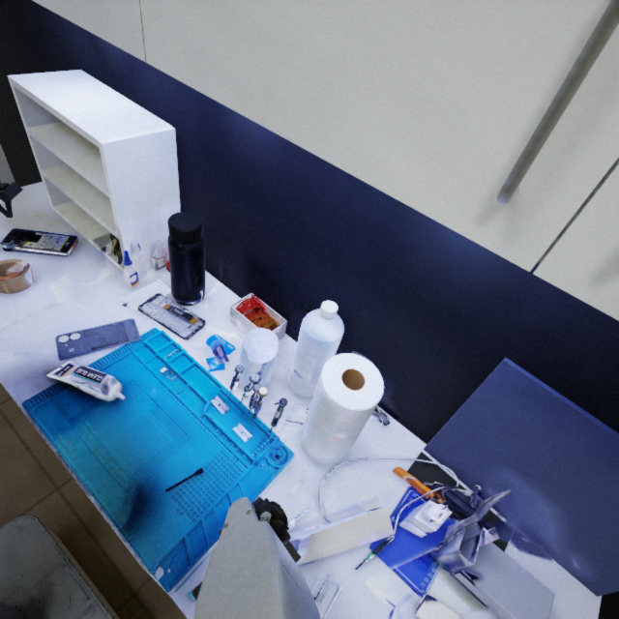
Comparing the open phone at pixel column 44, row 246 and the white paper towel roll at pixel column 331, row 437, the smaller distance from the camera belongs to the white paper towel roll.
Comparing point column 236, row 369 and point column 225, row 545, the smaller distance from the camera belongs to point column 225, row 545.
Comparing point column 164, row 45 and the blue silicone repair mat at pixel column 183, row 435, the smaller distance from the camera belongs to point column 164, row 45.
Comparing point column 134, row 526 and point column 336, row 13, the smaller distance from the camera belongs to point column 336, row 13.
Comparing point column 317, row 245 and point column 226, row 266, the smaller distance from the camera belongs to point column 317, row 245.
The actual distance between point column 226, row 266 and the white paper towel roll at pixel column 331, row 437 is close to 546 mm.
